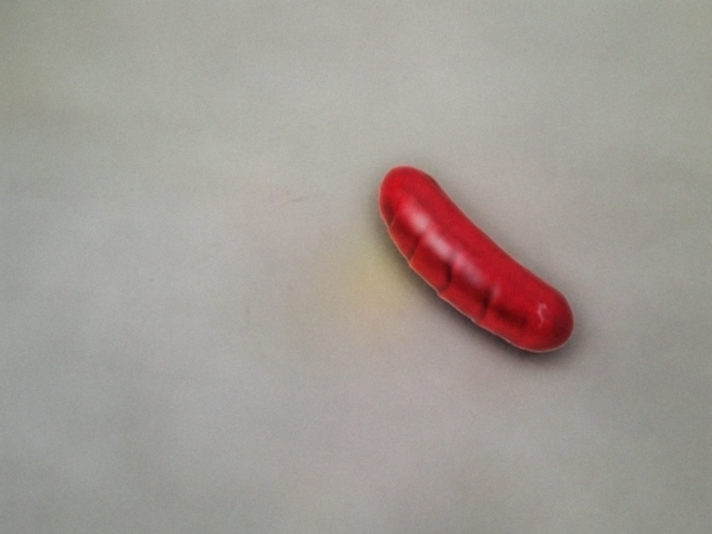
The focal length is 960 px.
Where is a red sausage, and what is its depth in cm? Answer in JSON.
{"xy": [422, 203], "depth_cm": 36.0}
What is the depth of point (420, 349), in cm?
36.2
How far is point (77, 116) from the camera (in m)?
0.426
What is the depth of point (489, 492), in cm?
33.5
